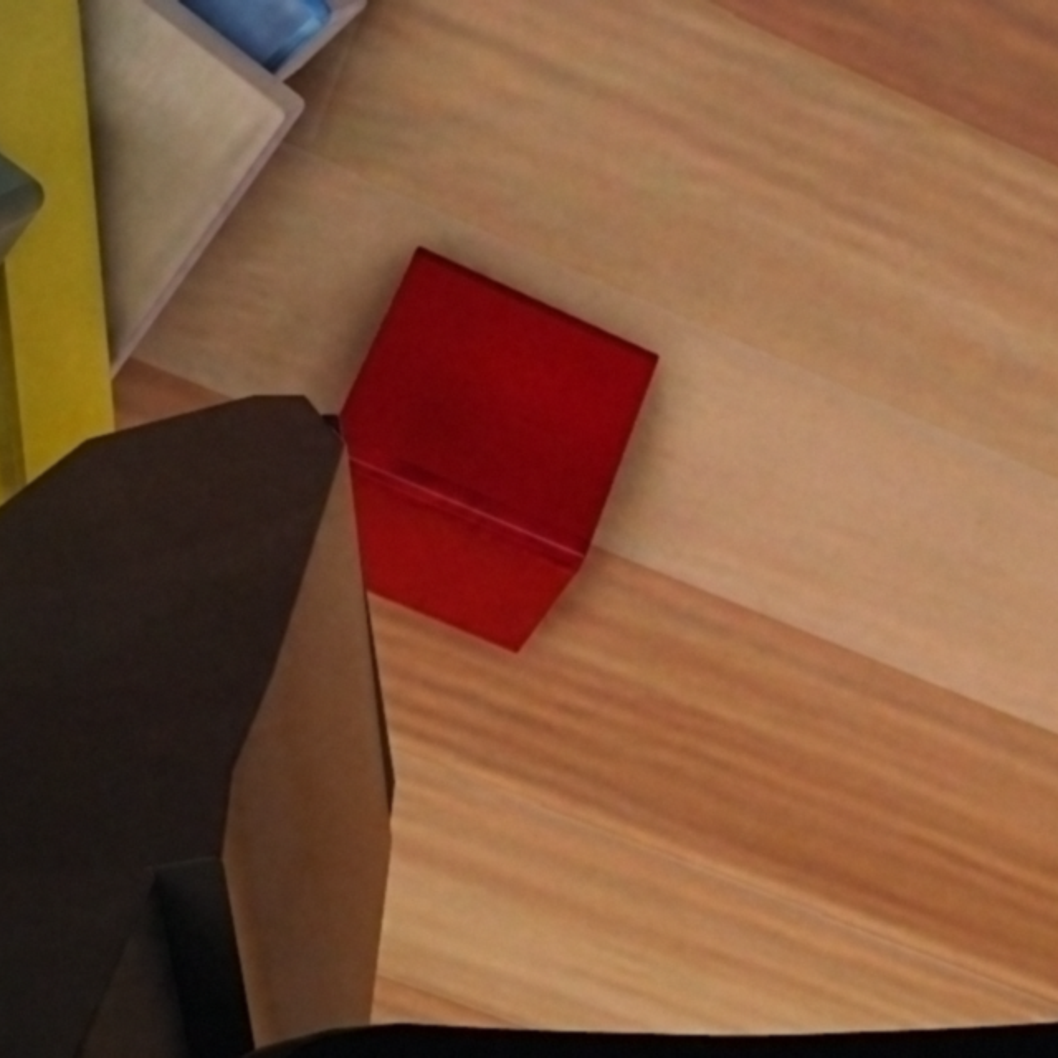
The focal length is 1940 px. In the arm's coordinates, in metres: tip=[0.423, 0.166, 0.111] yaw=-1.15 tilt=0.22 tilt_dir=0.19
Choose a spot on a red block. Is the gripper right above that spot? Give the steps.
Red block: at (465, 538)
Spot straight below the gripper: (749, 204)
Gap right in the image ≈ -0.030 m
Gap up in the image ≈ -0.031 m
Image right, in the arm's axes = (cos(yaw), sin(yaw)) = (cos(-1.15), sin(-1.15)) = (0.408, -0.913)
Image up, in the arm's axes = (-sin(yaw), cos(yaw)) = (0.913, 0.408)
Move = gap right × image right + gap up × image up = -0.030 × (0.408, -0.913) + (-0.031) × (0.913, 0.408) = (-0.041, 0.015) m
Goal = tip + move = (0.423, 0.166) + (-0.041, 0.015) = (0.382, 0.181) m
Distance to move = √((-0.041)² + 0.015²) = 0.044 m
Lined up (within 0.02 m)? 0.044 ≥ 0.02, so no
